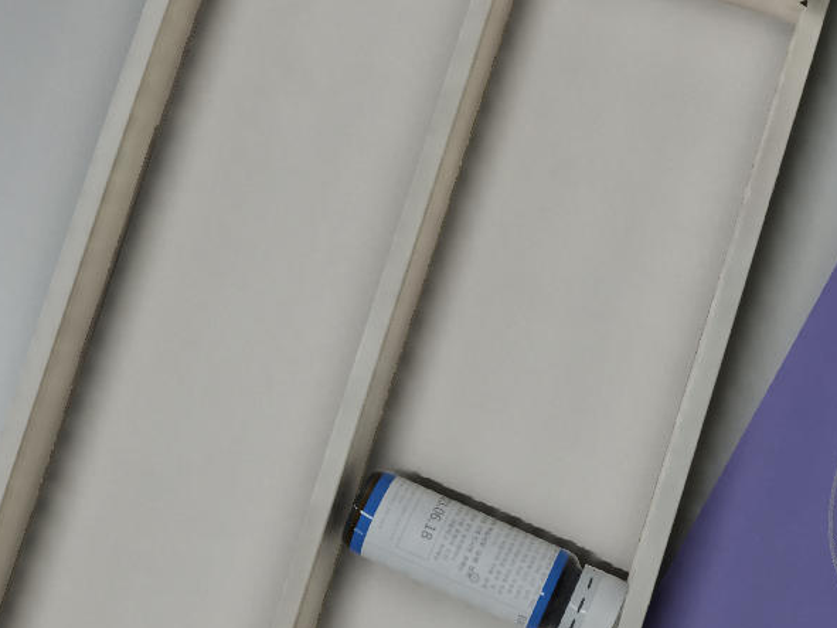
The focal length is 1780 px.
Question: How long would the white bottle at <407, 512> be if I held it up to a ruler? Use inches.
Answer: 2.5

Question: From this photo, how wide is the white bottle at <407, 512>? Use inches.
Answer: 0.9

